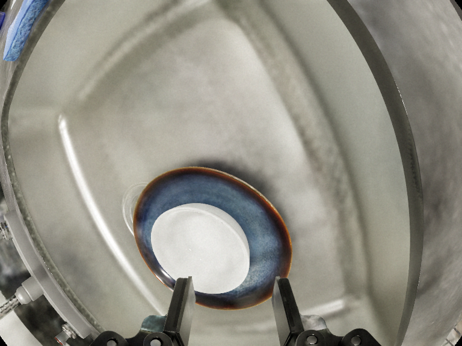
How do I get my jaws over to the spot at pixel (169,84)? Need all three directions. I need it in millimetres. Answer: left: 79 mm / up: 142 mm / forward: 160 mm
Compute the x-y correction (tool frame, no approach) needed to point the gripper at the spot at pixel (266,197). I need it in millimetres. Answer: right: 40 mm / up: 6 mm
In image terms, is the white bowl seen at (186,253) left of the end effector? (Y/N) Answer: Y
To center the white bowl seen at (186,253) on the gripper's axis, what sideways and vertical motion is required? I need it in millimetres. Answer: left: 62 mm / down: 80 mm
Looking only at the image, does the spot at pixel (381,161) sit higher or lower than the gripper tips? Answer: higher
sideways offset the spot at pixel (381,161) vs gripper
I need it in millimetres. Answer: right: 90 mm
